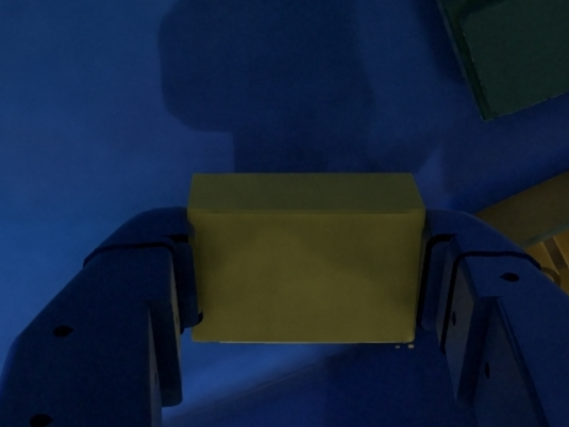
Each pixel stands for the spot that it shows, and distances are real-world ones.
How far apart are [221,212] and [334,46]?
30 millimetres

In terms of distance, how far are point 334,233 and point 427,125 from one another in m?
0.031

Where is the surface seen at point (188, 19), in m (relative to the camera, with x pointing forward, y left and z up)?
(0.105, 0.011, 0.023)

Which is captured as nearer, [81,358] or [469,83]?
[81,358]

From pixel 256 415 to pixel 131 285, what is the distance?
0.065 meters

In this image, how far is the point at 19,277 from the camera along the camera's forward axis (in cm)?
12.6

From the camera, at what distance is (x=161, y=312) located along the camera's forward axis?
3.11 inches

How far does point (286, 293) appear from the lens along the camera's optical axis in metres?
0.094

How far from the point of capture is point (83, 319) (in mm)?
76

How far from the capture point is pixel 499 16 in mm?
94

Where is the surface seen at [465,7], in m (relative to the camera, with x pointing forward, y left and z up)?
(0.096, -0.019, 0.022)

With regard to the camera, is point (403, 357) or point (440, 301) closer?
point (440, 301)

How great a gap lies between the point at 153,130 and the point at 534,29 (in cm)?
4.7

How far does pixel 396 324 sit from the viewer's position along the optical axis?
0.096 metres

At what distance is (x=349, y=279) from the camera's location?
0.093m

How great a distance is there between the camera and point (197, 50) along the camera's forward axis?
10.7cm
